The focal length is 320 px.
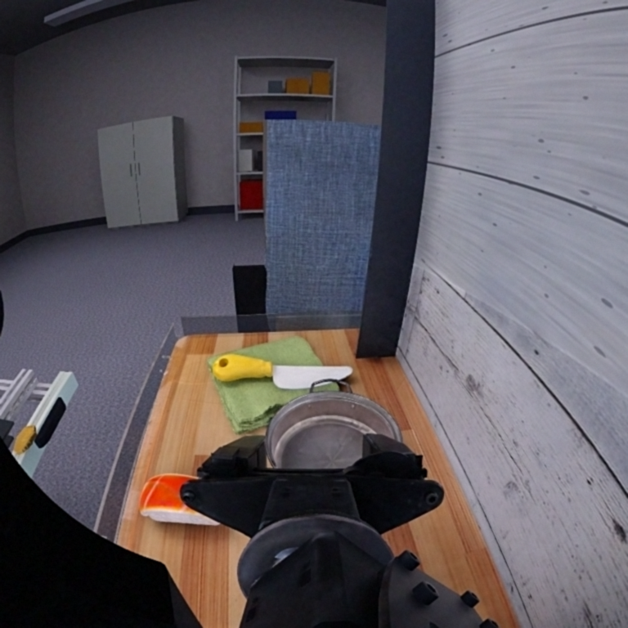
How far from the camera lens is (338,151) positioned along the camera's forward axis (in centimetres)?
30.9

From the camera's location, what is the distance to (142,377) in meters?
1.142

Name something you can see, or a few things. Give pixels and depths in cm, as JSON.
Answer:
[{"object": "knife", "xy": [293, 376], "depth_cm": 29.7}]

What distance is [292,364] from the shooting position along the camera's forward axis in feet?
1.053

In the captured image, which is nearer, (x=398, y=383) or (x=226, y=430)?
(x=226, y=430)

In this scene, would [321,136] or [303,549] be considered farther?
[321,136]

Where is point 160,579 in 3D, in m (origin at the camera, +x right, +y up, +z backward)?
(-0.008, -0.014, -0.011)

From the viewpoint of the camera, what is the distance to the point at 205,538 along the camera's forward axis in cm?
16.6

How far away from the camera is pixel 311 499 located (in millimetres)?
87

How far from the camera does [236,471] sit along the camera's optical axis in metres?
0.122

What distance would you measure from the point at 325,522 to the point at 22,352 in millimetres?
1883

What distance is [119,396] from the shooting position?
103.7 cm

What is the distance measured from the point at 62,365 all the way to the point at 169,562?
145.4 centimetres

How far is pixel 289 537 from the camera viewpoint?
0.203 ft

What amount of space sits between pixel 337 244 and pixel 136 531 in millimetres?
338

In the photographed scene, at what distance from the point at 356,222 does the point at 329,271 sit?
6.6cm

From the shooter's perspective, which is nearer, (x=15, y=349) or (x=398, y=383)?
(x=398, y=383)

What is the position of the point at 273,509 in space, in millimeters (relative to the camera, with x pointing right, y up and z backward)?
(-12, -55, -79)
